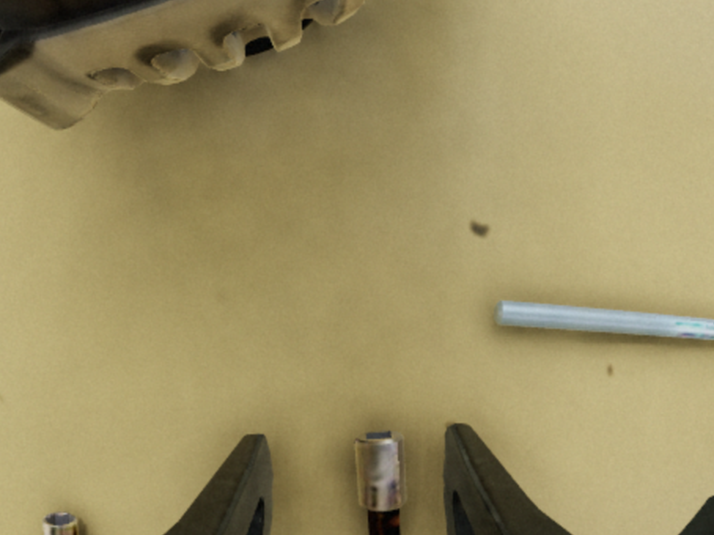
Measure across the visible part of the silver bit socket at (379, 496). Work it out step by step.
Physical size ≈ 1.2 cm
Edge pixels: (358, 498), (405, 494)
Size in pixels = sqrt((405 - 358)^2 + (498 - 494)^2) = 47 px
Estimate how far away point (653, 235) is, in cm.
11.2
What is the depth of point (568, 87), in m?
0.11
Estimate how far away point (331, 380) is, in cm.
11.6
